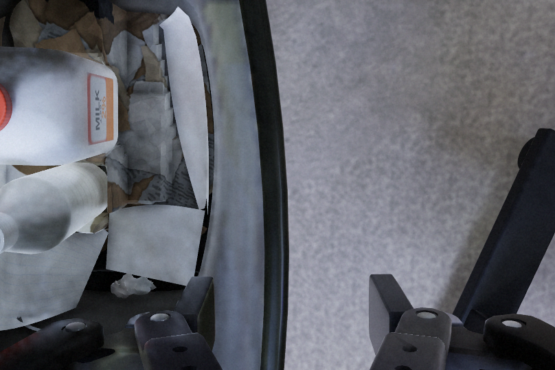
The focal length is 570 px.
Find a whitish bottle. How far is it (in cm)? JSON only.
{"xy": [49, 205], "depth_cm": 44.5}
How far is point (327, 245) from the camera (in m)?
0.784
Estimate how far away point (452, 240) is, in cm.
80.5
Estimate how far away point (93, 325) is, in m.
0.131
